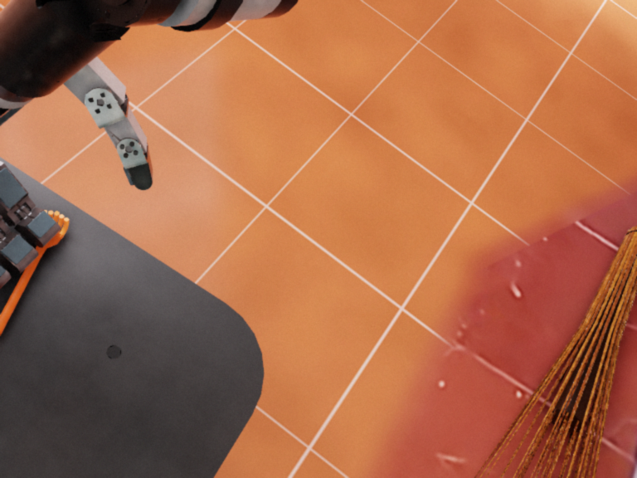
**Question:** How far back from the lens is the broom at <611, 298>? (in cm)
**Answer:** I'd estimate 127 cm.

**Question:** How far back from the lens is the spot at pixel <80, 281>? (in cm)
**Answer:** I'd estimate 64 cm.

**Question:** How far back from the lens is the spot at pixel <32, 179>? (in cm)
**Answer:** I'd estimate 67 cm.

**Question:** How far back from the lens is the spot at pixel <580, 373>? (in cm)
**Answer:** I'd estimate 115 cm.

**Question:** How far back from the lens is the spot at pixel <11, 385>? (in cm)
**Answer:** I'd estimate 58 cm.

**Question:** How far back from the lens is the spot at pixel <551, 370>? (in cm)
**Answer:** I'd estimate 119 cm.

